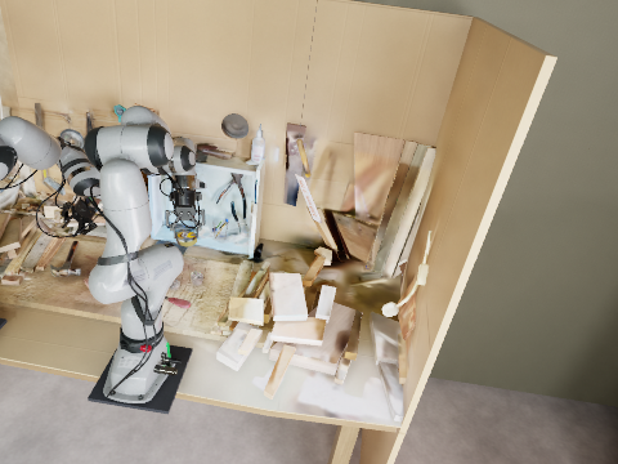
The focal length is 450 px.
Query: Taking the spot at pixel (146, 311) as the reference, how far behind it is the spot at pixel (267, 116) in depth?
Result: 0.64 meters
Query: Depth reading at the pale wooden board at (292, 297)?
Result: 1.54 meters
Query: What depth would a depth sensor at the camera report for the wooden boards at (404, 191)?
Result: 1.85 meters
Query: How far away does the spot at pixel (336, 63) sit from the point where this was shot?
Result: 1.68 meters
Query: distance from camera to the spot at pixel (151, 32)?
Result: 1.66 meters
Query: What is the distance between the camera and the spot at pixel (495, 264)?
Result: 2.13 meters
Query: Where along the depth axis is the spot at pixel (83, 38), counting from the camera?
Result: 1.67 meters
